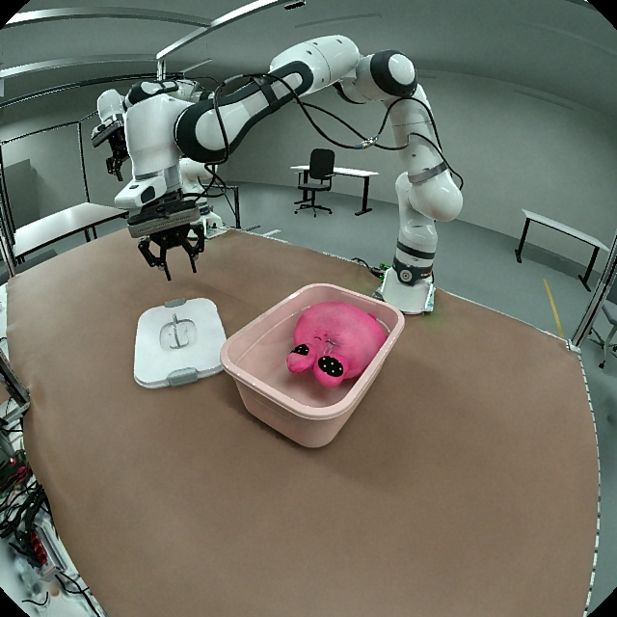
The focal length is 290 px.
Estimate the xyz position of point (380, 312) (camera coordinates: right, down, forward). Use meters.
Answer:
(0.153, 0.009, 0.598)

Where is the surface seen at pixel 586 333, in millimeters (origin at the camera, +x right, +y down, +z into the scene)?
(918, 81, 626)

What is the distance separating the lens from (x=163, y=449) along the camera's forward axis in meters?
0.42

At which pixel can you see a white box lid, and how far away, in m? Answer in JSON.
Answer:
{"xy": [197, 327], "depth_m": 0.715}

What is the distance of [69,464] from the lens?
35.0 centimetres

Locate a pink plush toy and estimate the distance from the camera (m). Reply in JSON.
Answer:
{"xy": [345, 336], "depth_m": 0.515}

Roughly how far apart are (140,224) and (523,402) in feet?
2.82

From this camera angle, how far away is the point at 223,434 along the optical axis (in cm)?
46.9

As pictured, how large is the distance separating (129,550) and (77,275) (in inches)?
47.15

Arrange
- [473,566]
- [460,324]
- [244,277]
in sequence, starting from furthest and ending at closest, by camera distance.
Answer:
[244,277], [460,324], [473,566]

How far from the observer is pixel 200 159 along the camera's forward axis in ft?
1.19

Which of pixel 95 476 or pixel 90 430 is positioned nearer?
pixel 95 476

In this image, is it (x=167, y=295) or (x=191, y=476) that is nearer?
(x=191, y=476)

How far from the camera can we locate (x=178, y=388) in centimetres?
55.0

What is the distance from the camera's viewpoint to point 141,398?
1.689ft

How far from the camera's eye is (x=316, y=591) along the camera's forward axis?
0.816 ft

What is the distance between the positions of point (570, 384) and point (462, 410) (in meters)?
0.41

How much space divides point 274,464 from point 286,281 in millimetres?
640

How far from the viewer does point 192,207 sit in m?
0.41
